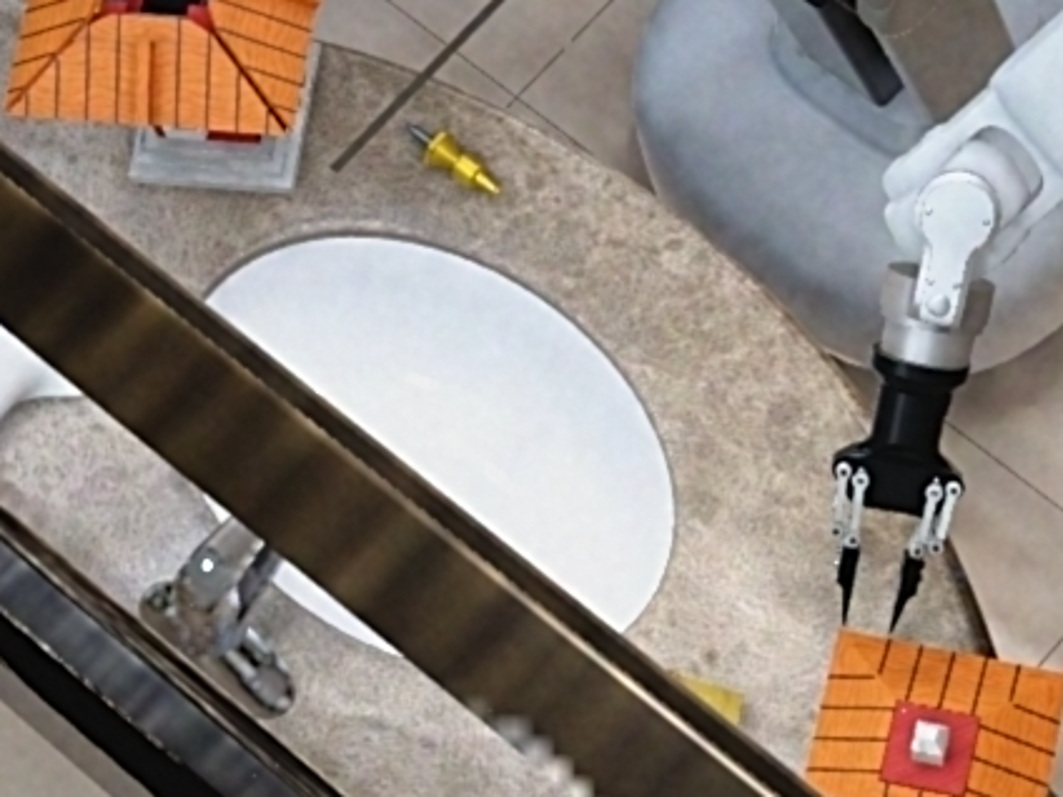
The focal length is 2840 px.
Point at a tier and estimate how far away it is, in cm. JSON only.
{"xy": [968, 785], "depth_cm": 200.3}
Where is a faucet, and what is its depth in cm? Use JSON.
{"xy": [216, 565], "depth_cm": 215.1}
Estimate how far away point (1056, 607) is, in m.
3.066
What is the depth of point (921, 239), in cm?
186.5
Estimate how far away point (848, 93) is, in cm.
290.7
